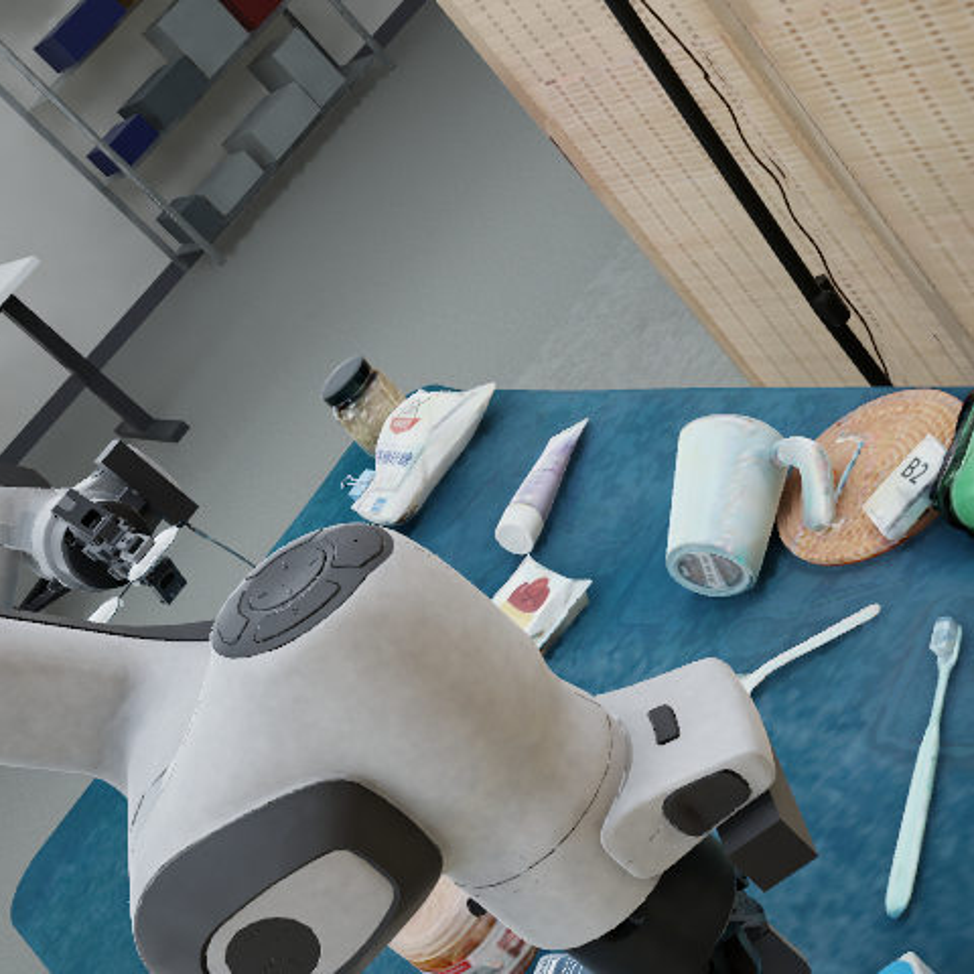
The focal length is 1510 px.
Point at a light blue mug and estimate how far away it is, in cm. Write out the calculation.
Position in the image: (719, 542)
Opposite edges: (744, 590), (763, 422)
Span in the image = sqrt((763 - 744)**2 + (590 - 422)**2) = 169 px
Actual span ~ 11.9 cm
Depth = focal length * actual span / span in the image = 1510 * 11.9 / 169 = 106.3 cm
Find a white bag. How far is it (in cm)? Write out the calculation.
Position in the image: (449, 425)
Opposite edges: (363, 517), (456, 391)
Span in the image = sqrt((456 - 363)**2 + (517 - 391)**2) = 157 px
Actual span ~ 15.7 cm
Depth = focal length * actual span / span in the image = 1510 * 15.7 / 157 = 151.0 cm
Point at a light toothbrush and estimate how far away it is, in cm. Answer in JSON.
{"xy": [903, 883], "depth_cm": 77.0}
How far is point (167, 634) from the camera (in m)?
0.63
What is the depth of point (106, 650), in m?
0.61
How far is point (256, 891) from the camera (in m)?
0.51
